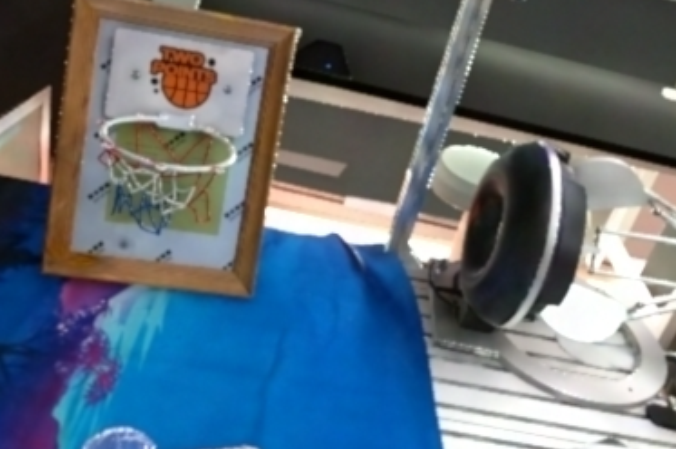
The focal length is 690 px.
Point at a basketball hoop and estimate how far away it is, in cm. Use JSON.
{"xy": [160, 145], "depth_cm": 84.7}
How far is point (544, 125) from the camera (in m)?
1.691
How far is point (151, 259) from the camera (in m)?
0.868
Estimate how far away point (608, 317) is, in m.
0.880
